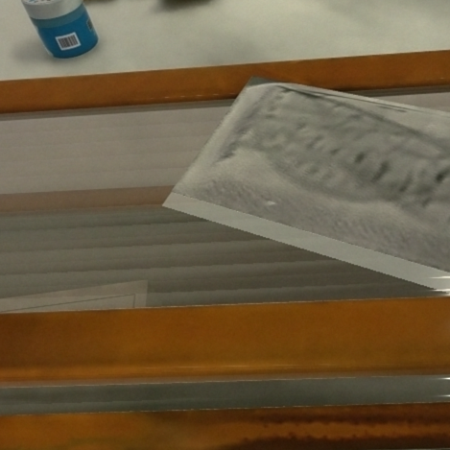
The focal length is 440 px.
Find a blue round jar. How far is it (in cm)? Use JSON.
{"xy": [79, 38], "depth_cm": 53.4}
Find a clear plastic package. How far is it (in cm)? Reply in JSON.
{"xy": [372, 194], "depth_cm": 15.5}
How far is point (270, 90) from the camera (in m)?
0.197
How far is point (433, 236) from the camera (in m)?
0.142
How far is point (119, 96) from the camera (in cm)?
21.1
